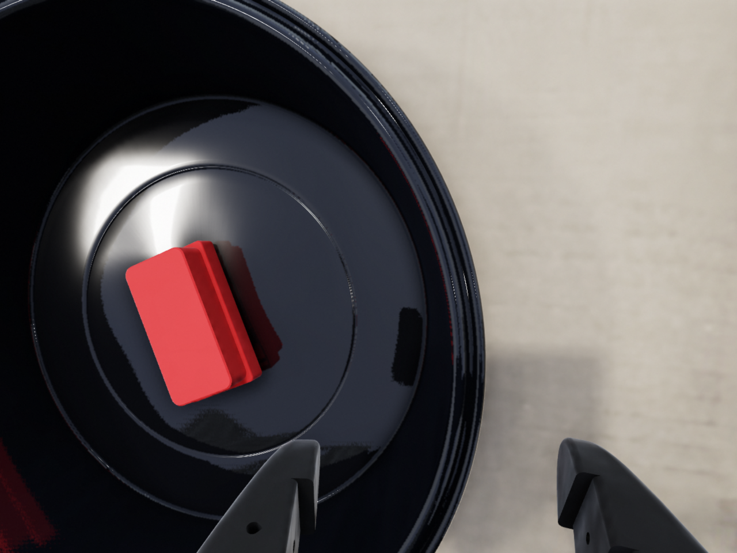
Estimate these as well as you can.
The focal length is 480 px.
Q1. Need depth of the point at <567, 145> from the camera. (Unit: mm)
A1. Measured from the camera, the point at <567, 145> is 113 millimetres away.

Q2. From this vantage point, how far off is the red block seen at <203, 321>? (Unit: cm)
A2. Relative to the camera, the red block seen at <203, 321> sits at a depth of 11.5 centimetres.

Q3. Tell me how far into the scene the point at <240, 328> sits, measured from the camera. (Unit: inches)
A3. Looking through the camera, the point at <240, 328> is about 4.9 inches away.

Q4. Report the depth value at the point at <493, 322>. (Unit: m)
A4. The distance between the lens and the point at <493, 322> is 0.120 metres.

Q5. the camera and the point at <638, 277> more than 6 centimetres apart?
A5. Yes.

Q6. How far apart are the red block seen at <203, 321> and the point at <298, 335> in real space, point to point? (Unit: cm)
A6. The point at <298, 335> lies at a distance from the red block seen at <203, 321> of about 2.5 centimetres.

